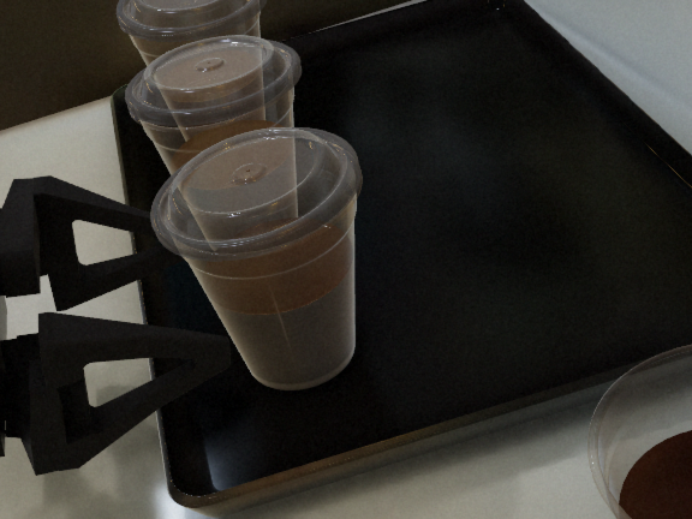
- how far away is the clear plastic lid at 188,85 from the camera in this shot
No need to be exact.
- 20 inches
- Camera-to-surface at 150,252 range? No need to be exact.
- 20 inches
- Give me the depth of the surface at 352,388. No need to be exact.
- 19 inches
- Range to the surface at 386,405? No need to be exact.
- 18 inches
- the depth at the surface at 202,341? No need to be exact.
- 16 inches
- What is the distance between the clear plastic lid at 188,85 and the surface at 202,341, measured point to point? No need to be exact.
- 6 inches
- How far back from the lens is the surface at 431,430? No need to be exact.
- 17 inches
